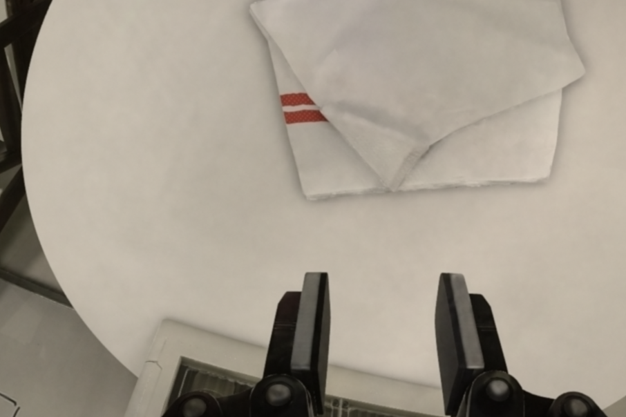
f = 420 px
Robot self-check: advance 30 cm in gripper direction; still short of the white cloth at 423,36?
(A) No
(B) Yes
A
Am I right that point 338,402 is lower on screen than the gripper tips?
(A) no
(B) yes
B
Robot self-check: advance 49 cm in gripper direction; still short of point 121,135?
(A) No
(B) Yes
A
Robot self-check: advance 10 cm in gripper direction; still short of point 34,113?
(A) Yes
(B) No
A
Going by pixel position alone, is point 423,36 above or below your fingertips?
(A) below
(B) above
B
